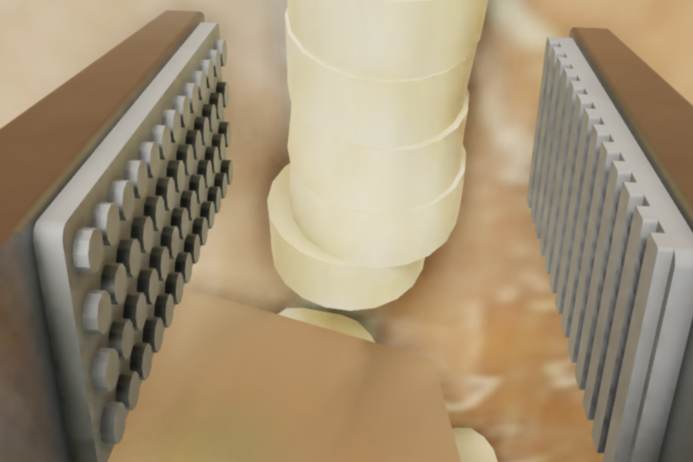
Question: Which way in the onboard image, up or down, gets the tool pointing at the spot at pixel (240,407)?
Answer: Down

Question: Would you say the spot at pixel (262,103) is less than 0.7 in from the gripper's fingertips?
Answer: No

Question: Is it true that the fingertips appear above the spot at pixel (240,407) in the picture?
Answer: Yes

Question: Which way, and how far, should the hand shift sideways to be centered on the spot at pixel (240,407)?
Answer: 1.0 in to the left

